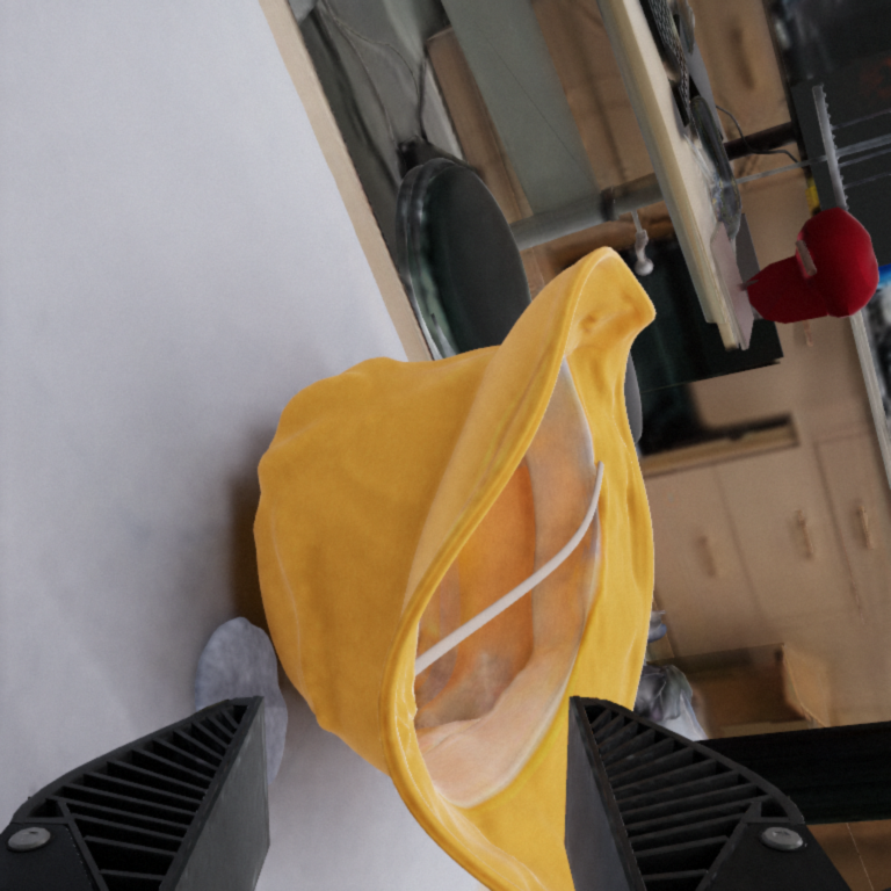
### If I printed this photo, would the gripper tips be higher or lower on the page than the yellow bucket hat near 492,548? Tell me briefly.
The gripper tips are lower in the photo.

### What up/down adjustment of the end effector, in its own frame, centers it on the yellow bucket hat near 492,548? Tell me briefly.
It's 16 mm down in the gripper's frame.

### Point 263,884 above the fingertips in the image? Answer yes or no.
No.

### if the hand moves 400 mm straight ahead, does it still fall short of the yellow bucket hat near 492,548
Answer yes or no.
No.

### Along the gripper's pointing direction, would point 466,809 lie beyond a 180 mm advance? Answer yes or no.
No.

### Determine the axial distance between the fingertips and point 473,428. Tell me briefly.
77 mm.

